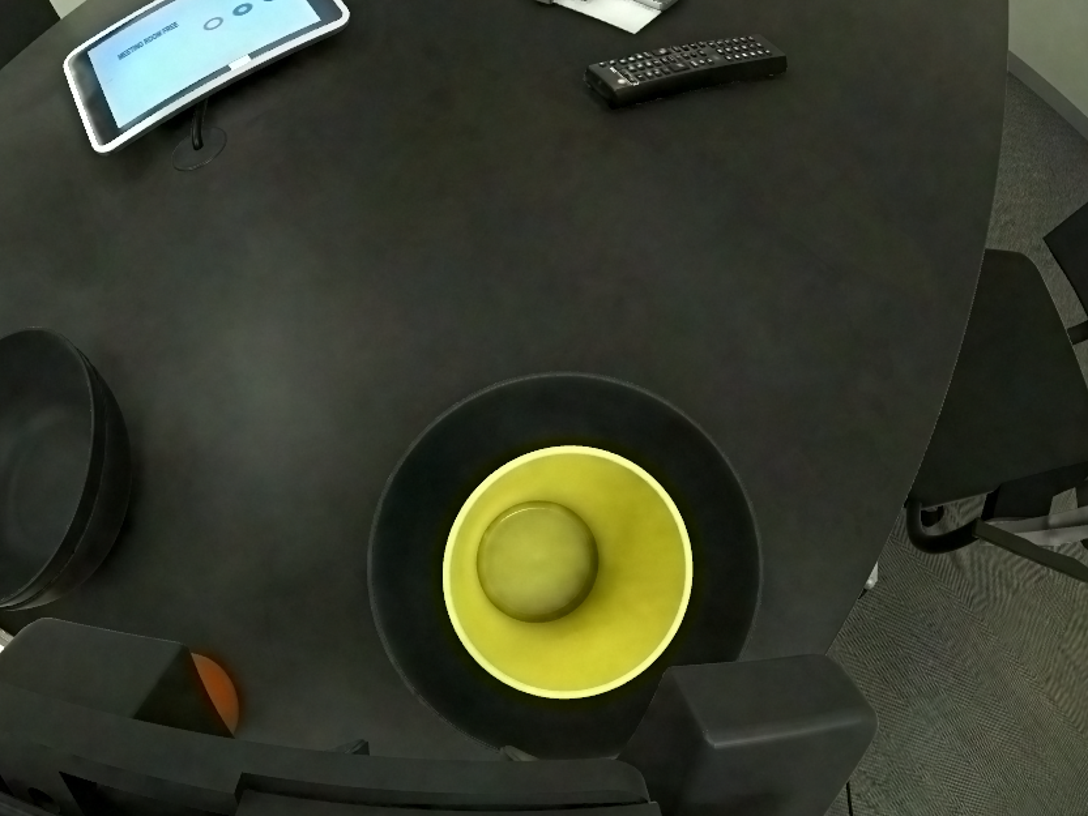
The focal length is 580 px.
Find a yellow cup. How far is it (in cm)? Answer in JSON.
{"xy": [538, 590], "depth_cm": 24.7}
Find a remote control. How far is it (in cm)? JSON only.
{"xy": [758, 60], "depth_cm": 39.4}
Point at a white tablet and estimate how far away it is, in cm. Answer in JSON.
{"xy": [191, 38], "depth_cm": 41.5}
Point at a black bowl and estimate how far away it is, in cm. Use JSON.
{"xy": [4, 477], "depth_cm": 32.0}
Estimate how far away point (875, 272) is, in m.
0.339
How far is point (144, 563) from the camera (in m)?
0.316
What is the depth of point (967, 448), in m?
0.558
